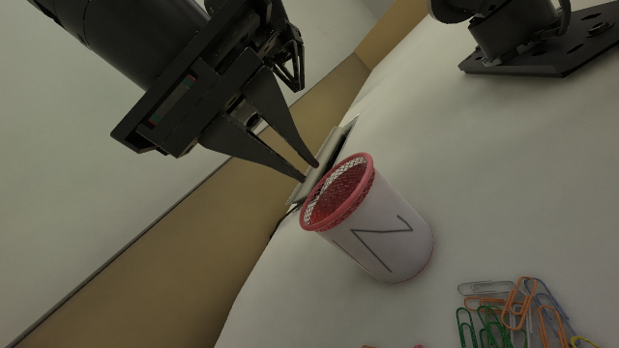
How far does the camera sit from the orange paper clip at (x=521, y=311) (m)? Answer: ~0.098 metres
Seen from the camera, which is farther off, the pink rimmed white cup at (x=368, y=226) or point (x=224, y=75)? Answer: The pink rimmed white cup at (x=368, y=226)
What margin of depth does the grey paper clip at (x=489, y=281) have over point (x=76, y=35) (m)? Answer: ~0.033 metres
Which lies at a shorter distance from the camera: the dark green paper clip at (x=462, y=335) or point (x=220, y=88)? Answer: Point (x=220, y=88)
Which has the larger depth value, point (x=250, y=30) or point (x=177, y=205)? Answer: Point (x=177, y=205)
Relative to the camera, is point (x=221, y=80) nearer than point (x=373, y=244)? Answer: Yes
